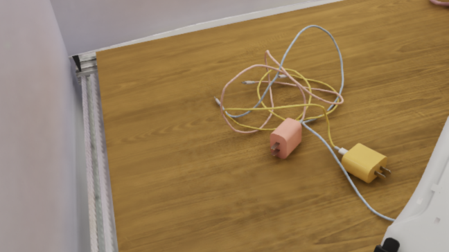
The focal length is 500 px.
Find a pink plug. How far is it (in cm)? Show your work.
Pixel: (283, 138)
Edge pixels: (271, 152), (300, 123)
Size in pixels = √((300 - 271)² + (152 - 123)²) = 41 px
Physical size ≈ 6.0 cm
Distance from the camera = focal length · physical size / size in pixels = 500 · 6.0 / 41 = 73.2 cm
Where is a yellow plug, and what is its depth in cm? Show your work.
Pixel: (359, 155)
Edge pixels: (345, 153), (381, 172)
Size in pixels = √((381 - 345)² + (172 - 153)²) = 41 px
Physical size ≈ 5.6 cm
Distance from the camera = focal length · physical size / size in pixels = 500 · 5.6 / 41 = 68.3 cm
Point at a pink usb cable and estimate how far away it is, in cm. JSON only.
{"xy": [276, 62], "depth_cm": 74.1}
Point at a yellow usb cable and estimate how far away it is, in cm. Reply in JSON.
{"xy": [231, 109], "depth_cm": 69.3}
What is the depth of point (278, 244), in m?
0.615
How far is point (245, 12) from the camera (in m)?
1.100
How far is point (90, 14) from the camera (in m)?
1.033
